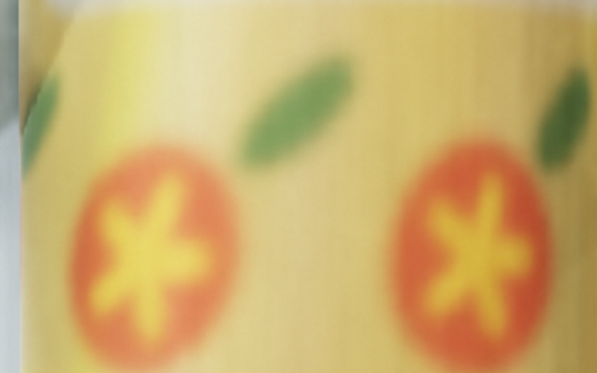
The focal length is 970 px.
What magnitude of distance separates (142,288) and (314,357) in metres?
0.016

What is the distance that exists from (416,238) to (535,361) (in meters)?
0.016

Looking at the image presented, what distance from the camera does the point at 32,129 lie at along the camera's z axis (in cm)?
9.4

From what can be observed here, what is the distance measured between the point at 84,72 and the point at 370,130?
2.7cm

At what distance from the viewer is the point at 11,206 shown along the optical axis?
11.4cm

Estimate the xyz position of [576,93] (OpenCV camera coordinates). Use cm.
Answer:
(2.5, -0.8, 8.6)

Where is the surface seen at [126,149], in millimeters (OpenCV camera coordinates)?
(-15, -3, 83)

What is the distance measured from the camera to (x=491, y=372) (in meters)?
0.080

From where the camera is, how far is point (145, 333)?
82 mm

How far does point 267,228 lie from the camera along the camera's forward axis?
78mm

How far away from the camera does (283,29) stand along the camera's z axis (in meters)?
0.079

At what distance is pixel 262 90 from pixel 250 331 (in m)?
0.020

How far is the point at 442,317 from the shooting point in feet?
0.259

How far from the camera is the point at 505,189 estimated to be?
81 mm

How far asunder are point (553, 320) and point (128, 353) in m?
0.037

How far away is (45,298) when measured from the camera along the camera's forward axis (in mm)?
91

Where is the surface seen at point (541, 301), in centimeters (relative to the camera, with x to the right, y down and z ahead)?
(2.1, 1.0, 8.3)

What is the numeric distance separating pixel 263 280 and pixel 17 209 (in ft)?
0.156
